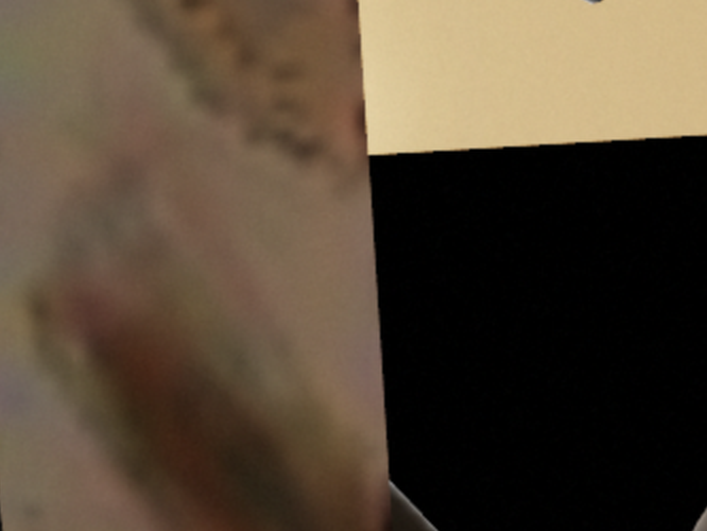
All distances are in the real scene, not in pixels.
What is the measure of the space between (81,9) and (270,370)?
1.9 cm

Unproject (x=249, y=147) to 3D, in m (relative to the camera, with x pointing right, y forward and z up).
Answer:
(-0.005, 0.069, 0.005)

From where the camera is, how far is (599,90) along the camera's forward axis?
1.524 metres

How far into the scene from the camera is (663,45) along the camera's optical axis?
147.1 centimetres

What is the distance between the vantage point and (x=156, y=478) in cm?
7.2

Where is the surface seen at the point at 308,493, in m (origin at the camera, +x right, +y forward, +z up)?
(-0.002, 0.073, -0.011)

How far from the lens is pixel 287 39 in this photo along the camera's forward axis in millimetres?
68

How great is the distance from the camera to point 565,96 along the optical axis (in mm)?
1530

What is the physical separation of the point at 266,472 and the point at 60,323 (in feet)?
0.040

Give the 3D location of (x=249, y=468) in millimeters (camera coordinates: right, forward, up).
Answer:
(-5, 73, -10)

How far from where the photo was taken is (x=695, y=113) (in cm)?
156.7

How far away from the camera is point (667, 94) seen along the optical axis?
1537mm

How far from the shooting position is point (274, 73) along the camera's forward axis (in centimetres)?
6.8

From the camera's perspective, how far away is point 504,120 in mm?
1558
